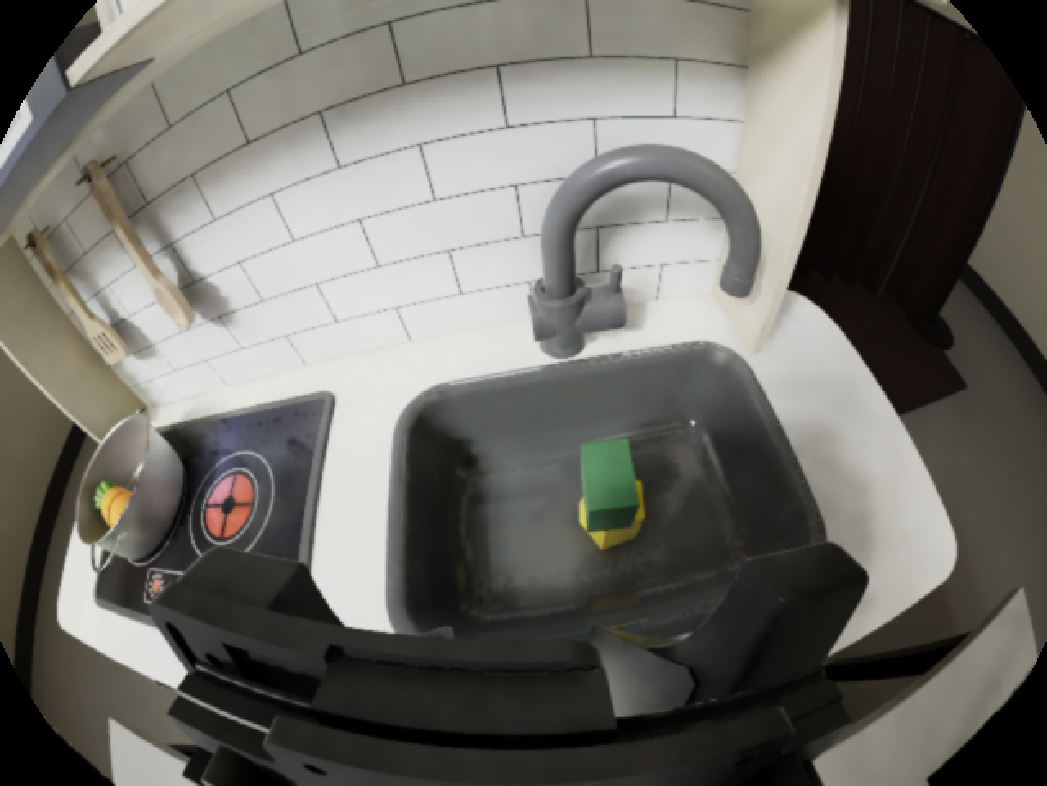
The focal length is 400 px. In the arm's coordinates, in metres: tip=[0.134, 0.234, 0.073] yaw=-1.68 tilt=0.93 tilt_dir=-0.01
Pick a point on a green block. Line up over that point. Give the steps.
Green block: at (606, 500)
Where the gripper would land: (532, 639)
Gap right in the picture ≈ 0.040 m
Gap up in the picture ≈ 0.066 m
Picture right, in the arm's axes = (cos(yaw), sin(yaw)) = (cos(-1.68), sin(-1.68)) = (-0.109, -0.994)
Picture up, in the arm's axes = (-sin(yaw), cos(yaw)) = (0.994, -0.109)
Move = gap right × picture right + gap up × picture up = 0.040 × (-0.109, -0.994) + 0.066 × (0.994, -0.109) = (0.061, -0.047) m
Goal = tip + move = (0.134, 0.234) + (0.061, -0.047) = (0.195, 0.187) m
Distance to move = √(0.061² + (-0.047)²) = 0.077 m
Lined up already (within 0.02 m)? 0.077 ≥ 0.02, so no
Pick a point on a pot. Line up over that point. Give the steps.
Pot: at (159, 496)
Where the gripper would land: (532, 639)
Gap right in the picture ≈ -0.271 m
Gap up in the picture ≈ 0.056 m
Picture right, in the arm's axes = (cos(yaw), sin(yaw)) = (cos(-1.68), sin(-1.68)) = (-0.109, -0.994)
Picture up, in the arm's axes = (-sin(yaw), cos(yaw)) = (0.994, -0.109)
Move = gap right × picture right + gap up × picture up = -0.271 × (-0.109, -0.994) + 0.056 × (0.994, -0.109) = (0.085, 0.263) m
Goal = tip + move = (0.134, 0.234) + (0.085, 0.263) = (0.219, 0.497) m
Distance to move = √(0.085² + 0.263²) = 0.276 m
Lined up already (within 0.02 m)? 0.276 ≥ 0.02, so no
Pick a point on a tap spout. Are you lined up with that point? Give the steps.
Tap spout: at (732, 197)
Where the gripper would land: (532, 639)
Gap right in the picture ≈ 0.116 m
Gap up in the picture ≈ 0.165 m
Picture right, in the arm's axes = (cos(yaw), sin(yaw)) = (cos(-1.68), sin(-1.68)) = (-0.109, -0.994)
Picture up, in the arm's axes = (-sin(yaw), cos(yaw)) = (0.994, -0.109)
Move = gap right × picture right + gap up × picture up = 0.116 × (-0.109, -0.994) + 0.165 × (0.994, -0.109) = (0.151, -0.133) m
Goal = tip + move = (0.134, 0.234) + (0.151, -0.133) = (0.285, 0.101) m
Distance to move = √(0.151² + (-0.133)²) = 0.201 m
Lined up (within 0.02 m)? 0.201 ≥ 0.02, so no
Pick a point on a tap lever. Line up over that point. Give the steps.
Tap lever: at (615, 316)
Where the gripper would land: (532, 639)
Gap right in the picture ≈ 0.062 m
Gap up in the picture ≈ 0.181 m
Picture right, in the arm's axes = (cos(yaw), sin(yaw)) = (cos(-1.68), sin(-1.68)) = (-0.109, -0.994)
Picture up, in the arm's axes = (-sin(yaw), cos(yaw)) = (0.994, -0.109)
Move = gap right × picture right + gap up × picture up = 0.062 × (-0.109, -0.994) + 0.181 × (0.994, -0.109) = (0.173, -0.081) m
Goal = tip + move = (0.134, 0.234) + (0.173, -0.081) = (0.307, 0.153) m
Distance to move = √(0.173² + (-0.081)²) = 0.191 m
Lined up already (within 0.02 m)? 0.191 ≥ 0.02, so no
